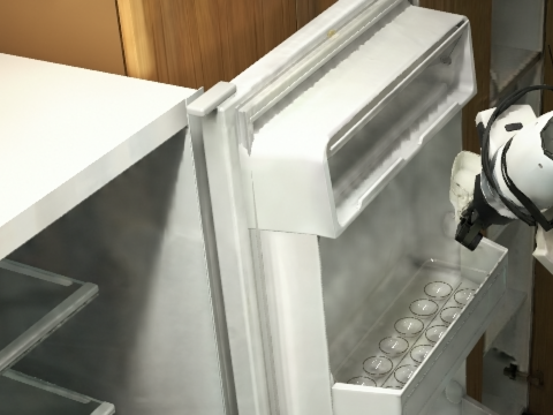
Please report the distance between the lens and the clear egg tray at column 430, row 283.
1.9 m

Could you estimate how much farther the spot at pixel column 474, row 337 is from the camera than the spot at pixel column 309, row 126?
0.3 m

distance from camera to the spot at pixel column 290, row 315?
1.6 m

Estimate the distance between the camera and the spot at pixel column 514, row 98.
1.4 m

What's the as-the-crow-flies distance from the clear egg tray at column 430, row 283 to the spot at pixel column 375, row 300?
0.1 m

Judge whether the spot at pixel column 272, row 59 lies more than 2 m away from the camera. (yes/no)
No

Camera-to-spot at pixel column 513, row 398 range?
3.4 m

The spot at pixel column 375, row 300 — depth?
1.9 m

